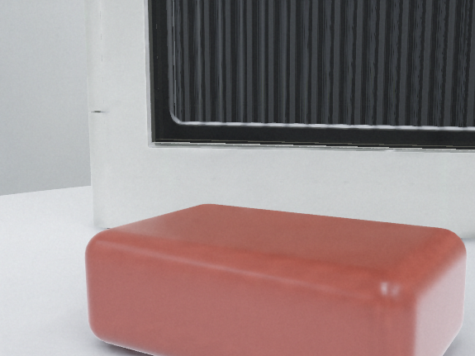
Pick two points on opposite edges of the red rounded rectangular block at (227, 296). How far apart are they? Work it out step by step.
True span ≈ 10.6 cm
Endpoints: (85, 281), (462, 321)
Span in the image = √((462 − 85)² + (321 − 281)²) = 379 px
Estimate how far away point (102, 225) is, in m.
0.346
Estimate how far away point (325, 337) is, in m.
0.140
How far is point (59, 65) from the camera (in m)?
0.666
